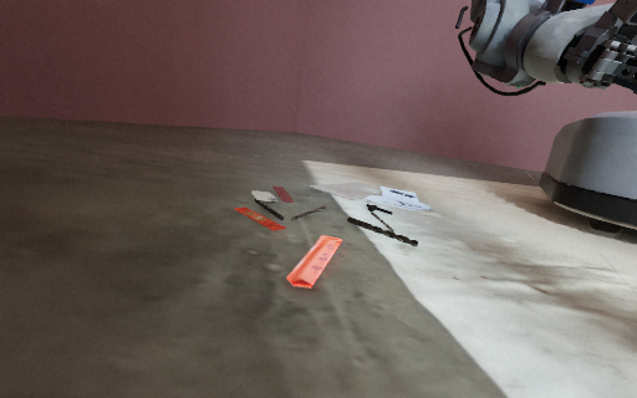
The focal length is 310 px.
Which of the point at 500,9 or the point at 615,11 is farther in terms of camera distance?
the point at 500,9

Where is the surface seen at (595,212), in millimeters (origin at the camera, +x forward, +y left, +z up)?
(607, -547, -26)

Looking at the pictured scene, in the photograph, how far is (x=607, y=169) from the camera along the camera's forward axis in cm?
59.5

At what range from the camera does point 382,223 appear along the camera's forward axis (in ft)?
1.70

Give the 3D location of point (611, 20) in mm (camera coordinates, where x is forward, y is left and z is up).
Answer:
(301, -287, 175)

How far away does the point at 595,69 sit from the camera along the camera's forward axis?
10.35 inches

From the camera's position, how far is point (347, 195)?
26.77 inches

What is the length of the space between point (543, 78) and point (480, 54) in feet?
0.36

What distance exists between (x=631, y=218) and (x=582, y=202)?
78mm

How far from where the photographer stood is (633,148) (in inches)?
22.09

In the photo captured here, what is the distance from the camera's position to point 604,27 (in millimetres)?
307

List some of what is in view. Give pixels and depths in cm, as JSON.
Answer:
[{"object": "orange drill bit packet", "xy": [270, 223], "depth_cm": 44.4}, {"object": "white paper leaflet", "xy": [392, 200], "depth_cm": 68.4}, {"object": "greyish beige sheet", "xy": [360, 190], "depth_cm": 74.9}, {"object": "orange plastic sleeve", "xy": [310, 266], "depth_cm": 32.8}]

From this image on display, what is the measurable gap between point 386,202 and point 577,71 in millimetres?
389

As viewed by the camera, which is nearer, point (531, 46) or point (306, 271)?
point (306, 271)

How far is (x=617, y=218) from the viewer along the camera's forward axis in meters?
0.58

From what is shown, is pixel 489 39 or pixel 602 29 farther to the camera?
pixel 489 39

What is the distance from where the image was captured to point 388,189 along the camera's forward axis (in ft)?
2.63

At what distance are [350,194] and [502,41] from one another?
15.23 inches
